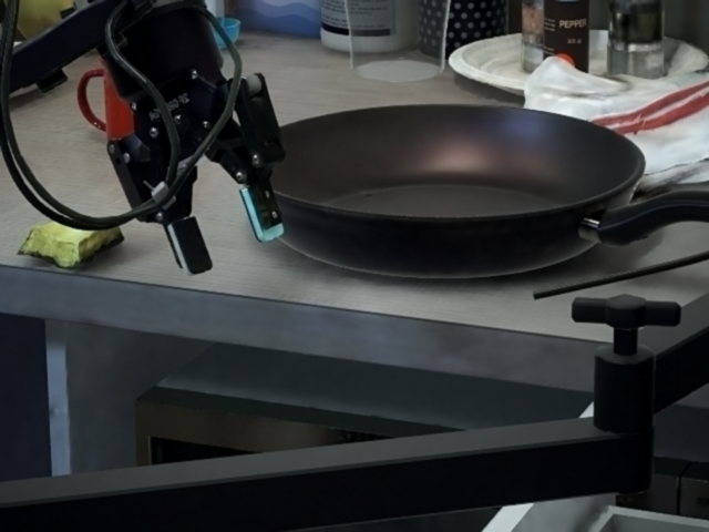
* **camera-to-black frying pan seen at (500,172) distance:** 2.25 m
* **range to the spot at (657,133):** 2.24 m
* **more remote of the spot at (201,247) and the spot at (290,136):** The spot at (290,136)
* **camera depth of the spot at (476,494):** 1.12 m
